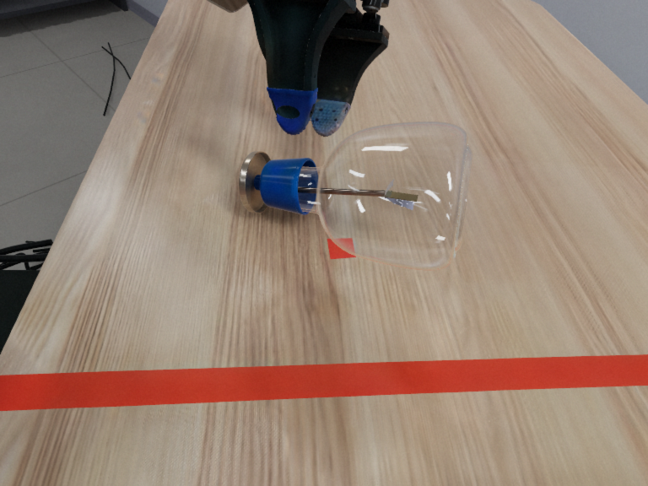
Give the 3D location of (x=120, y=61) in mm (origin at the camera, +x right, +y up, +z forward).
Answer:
(-930, 830, 1870)

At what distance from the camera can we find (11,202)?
1.278m

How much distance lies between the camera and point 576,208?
0.359 meters

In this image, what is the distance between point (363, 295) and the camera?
283mm

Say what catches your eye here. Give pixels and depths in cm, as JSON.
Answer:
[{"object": "blue stopper", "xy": [256, 184], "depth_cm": 30.9}, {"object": "clear glass container", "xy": [385, 181], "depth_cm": 23.6}]

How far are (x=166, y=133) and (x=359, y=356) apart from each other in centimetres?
27.6

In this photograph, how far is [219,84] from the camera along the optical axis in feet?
1.476

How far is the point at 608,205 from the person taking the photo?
36.5cm

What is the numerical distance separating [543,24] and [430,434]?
66.9cm

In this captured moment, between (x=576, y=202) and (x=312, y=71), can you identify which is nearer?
(x=312, y=71)

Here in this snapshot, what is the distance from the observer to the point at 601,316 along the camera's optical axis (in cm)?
28.6

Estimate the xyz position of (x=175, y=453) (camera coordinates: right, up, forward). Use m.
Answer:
(-0.077, -0.109, 0.211)

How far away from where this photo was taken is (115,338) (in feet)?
0.819

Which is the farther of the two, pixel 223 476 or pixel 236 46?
pixel 236 46

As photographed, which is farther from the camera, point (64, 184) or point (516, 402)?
point (64, 184)

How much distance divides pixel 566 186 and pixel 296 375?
1.003 feet

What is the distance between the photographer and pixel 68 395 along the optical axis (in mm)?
226

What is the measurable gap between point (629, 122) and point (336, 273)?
40.6 centimetres
